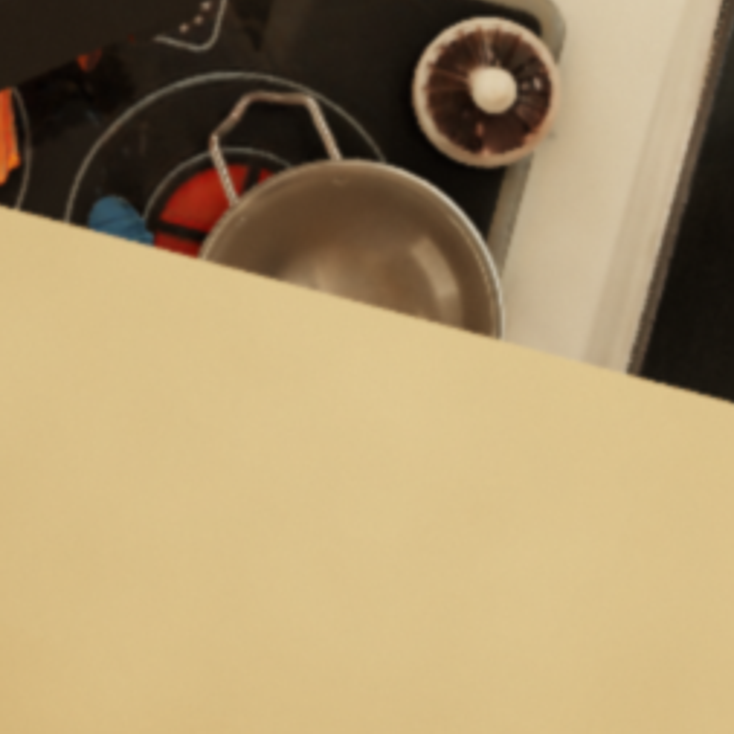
Q: Tell me the distance between the camera and the point at column 413, row 108. [feet] Roughly is fine. Return JSON.
A: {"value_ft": 4}
Q: How far away from the viewer does the point at column 413, row 18 sit? [feet] Roughly is fine. Return JSON.
A: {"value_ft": 4}
Q: distance from camera to the point at column 221, row 149? [feet] Roughly is fine. Return JSON.
A: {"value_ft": 4}
Q: For this image, determine the depth of the point at column 546, row 149. [feet] Roughly is fine. Return JSON.
A: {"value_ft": 4}
